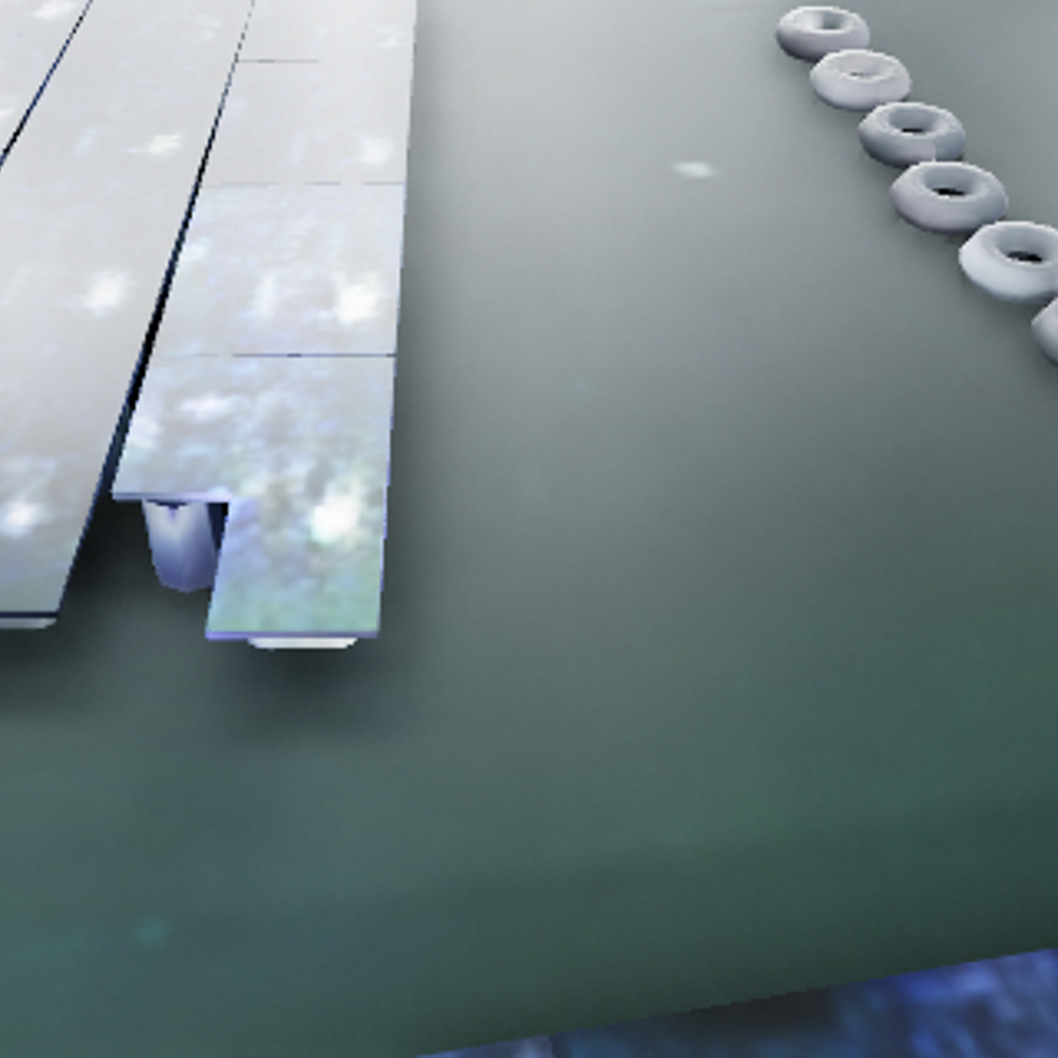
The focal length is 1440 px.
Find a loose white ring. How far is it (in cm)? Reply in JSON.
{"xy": [887, 84], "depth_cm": 23.4}
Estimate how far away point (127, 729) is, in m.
0.137
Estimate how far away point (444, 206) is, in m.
0.214
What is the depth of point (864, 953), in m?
0.118
